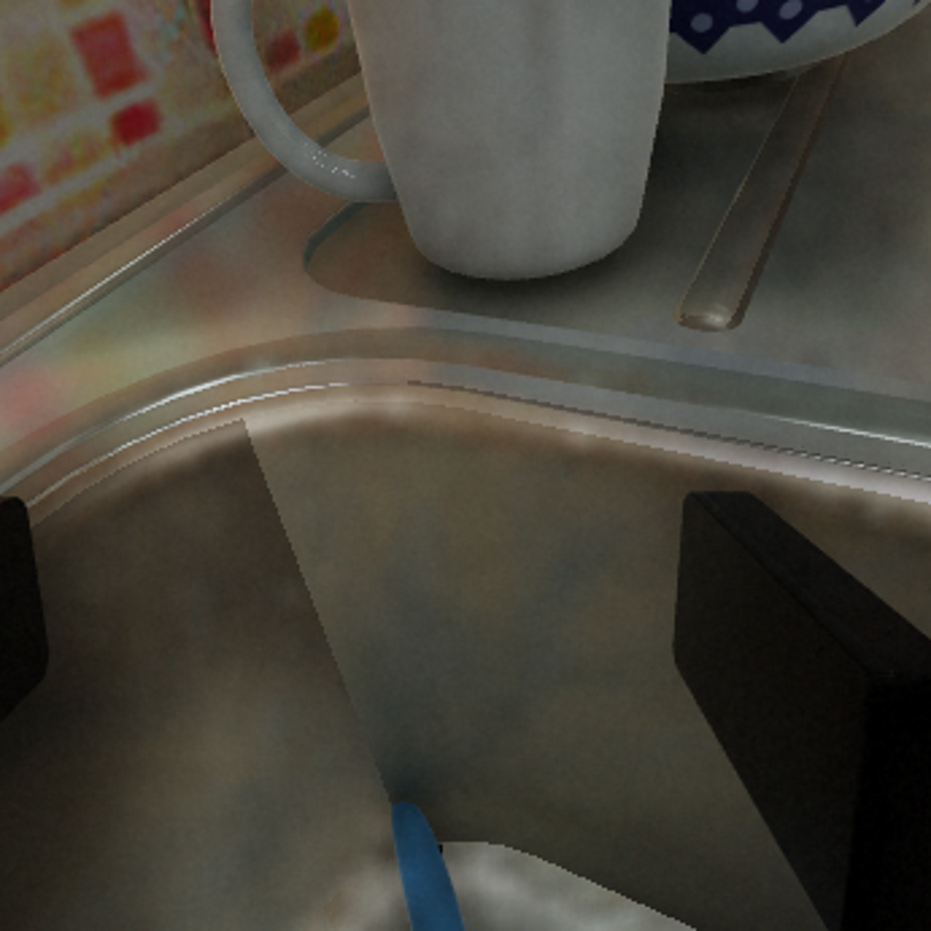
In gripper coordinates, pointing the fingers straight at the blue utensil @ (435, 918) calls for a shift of 1 cm to the right and 12 cm down.
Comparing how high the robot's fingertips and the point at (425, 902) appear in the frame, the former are higher.
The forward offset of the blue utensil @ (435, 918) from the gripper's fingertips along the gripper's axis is 7 cm.
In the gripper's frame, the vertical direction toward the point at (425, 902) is down.
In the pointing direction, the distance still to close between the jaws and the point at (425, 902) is 7 cm.
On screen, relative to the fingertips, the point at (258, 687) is lower.
